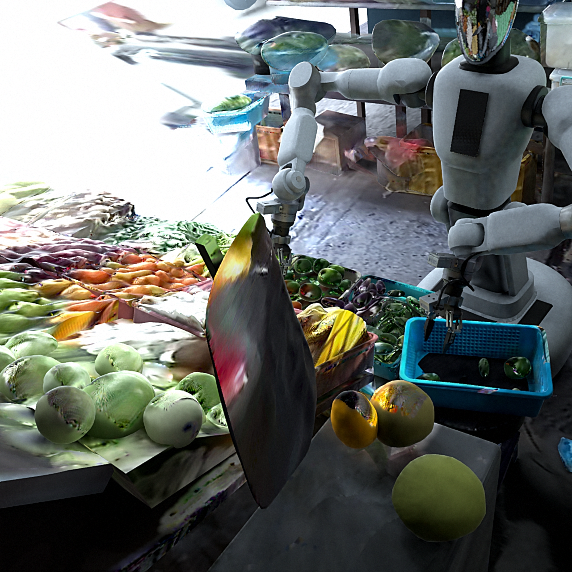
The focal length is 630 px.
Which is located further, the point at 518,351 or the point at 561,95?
the point at 518,351

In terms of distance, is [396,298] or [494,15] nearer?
[494,15]

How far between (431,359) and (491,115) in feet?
2.202

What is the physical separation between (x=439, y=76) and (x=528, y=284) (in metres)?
0.840

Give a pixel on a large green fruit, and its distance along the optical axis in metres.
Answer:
(454, 509), 1.083 metres

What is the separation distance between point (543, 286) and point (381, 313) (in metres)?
0.677

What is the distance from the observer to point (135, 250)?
2.195 metres

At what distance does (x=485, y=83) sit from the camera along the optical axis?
1555mm

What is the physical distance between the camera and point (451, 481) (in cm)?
110.9

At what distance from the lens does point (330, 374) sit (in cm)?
150.5

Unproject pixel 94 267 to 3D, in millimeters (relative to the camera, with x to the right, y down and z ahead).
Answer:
(-619, -60, 2023)

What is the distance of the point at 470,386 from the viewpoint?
1530 millimetres

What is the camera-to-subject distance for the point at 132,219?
2.721m

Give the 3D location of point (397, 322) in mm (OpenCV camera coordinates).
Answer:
(328, 108, 1836)

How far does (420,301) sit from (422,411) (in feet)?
1.398

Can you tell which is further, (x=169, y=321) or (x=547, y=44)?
(x=547, y=44)

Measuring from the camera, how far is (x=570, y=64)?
2488 millimetres

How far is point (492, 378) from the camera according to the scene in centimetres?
167.8
